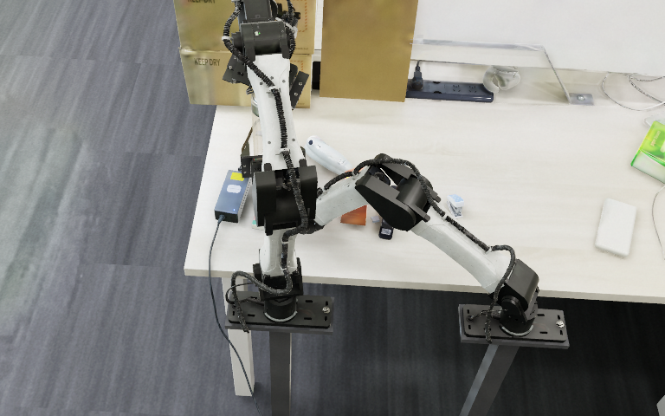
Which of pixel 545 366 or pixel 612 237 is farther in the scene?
pixel 545 366

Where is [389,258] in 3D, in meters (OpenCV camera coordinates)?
(0.120, 0.107, 1.587)

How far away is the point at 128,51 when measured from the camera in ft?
10.181

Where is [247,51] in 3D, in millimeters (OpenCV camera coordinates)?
(-127, -233, 1115)

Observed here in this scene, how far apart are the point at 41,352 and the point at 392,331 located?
105.0cm

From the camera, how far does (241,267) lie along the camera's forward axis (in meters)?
1.555

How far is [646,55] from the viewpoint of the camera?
182.3cm

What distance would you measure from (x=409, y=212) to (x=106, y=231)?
1.481 metres

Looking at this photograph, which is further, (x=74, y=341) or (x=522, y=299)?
(x=74, y=341)

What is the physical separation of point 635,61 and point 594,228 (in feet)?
1.540

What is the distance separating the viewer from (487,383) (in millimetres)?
1626

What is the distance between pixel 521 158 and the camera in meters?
1.795

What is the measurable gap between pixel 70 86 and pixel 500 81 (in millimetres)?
1794

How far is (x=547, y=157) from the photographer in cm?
180.1

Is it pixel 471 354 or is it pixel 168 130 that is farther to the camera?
pixel 168 130

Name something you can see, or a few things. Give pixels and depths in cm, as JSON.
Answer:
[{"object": "metal bracket", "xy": [588, 100], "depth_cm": 193.3}, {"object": "black power strip", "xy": [479, 91], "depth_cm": 191.7}, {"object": "black power adapter", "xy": [235, 206], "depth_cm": 161.3}, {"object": "white power bank", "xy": [611, 219], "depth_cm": 166.5}]

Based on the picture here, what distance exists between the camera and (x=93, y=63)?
9.989 ft

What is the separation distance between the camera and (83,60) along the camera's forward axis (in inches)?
120.29
